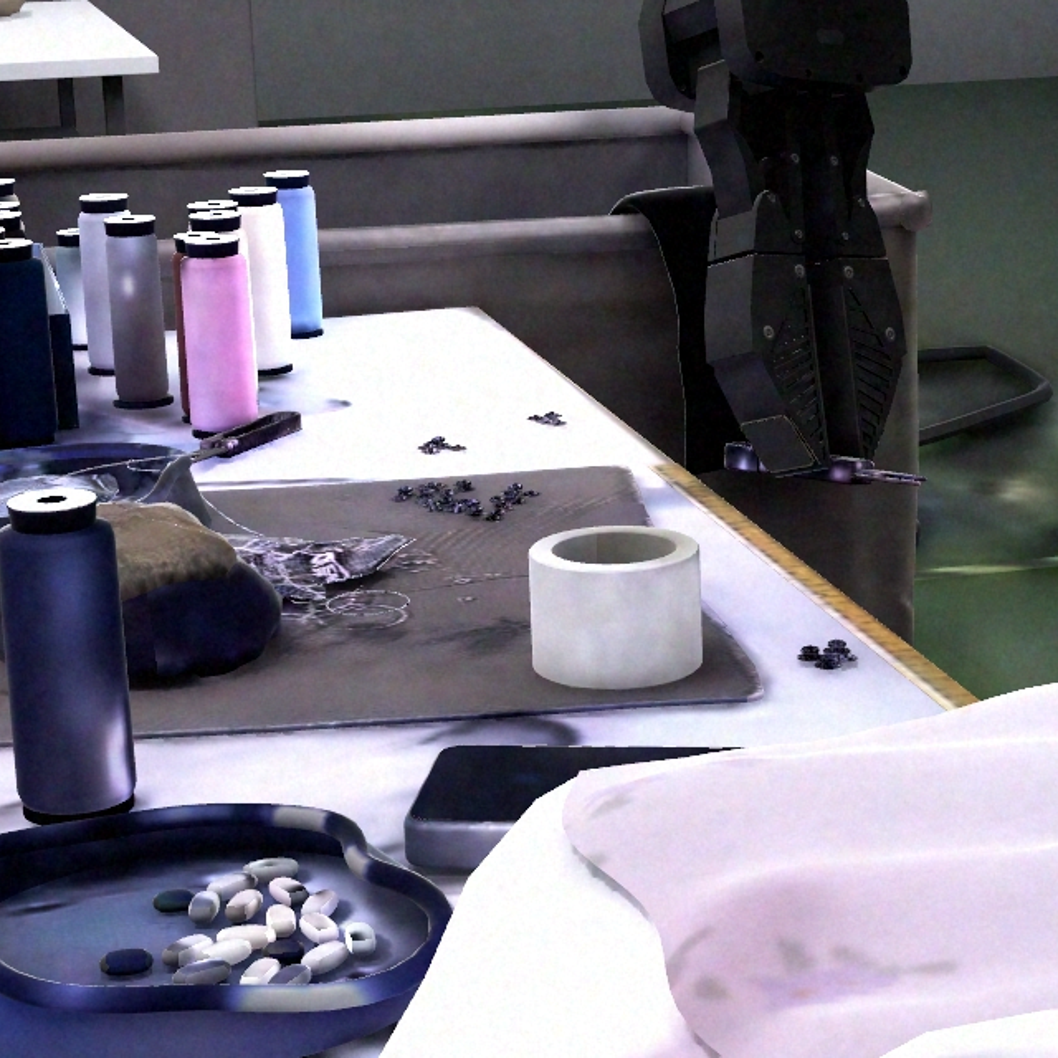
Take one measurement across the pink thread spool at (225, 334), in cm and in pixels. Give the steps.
True size ≈ 3.5 cm
Opposite edges: (185, 338), (251, 333)
Size in pixels = sqrt((251 - 185)^2 + (338 - 333)^2) = 66 px
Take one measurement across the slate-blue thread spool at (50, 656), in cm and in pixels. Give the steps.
True size ≈ 3.8 cm
Opposite edges: (5, 661), (125, 650)
Size in pixels = sqrt((125 - 5)^2 + (661 - 650)^2) = 121 px
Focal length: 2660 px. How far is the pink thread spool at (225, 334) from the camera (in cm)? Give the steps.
Distance from the camera = focal length * true size / size in pixels = 2660 * 3.5 / 66 = 141.1 cm
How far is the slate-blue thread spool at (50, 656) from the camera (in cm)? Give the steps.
Distance from the camera = focal length * true size / size in pixels = 2660 * 3.8 / 121 = 83.5 cm
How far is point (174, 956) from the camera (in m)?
0.748
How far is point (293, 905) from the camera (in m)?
0.788
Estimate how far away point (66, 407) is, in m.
1.438
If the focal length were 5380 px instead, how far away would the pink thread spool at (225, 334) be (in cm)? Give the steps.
Distance from the camera = focal length * true size / size in pixels = 5380 * 3.5 / 66 = 285.3 cm
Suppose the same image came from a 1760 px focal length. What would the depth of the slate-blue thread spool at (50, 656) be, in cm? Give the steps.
Distance from the camera = focal length * true size / size in pixels = 1760 * 3.8 / 121 = 55.3 cm
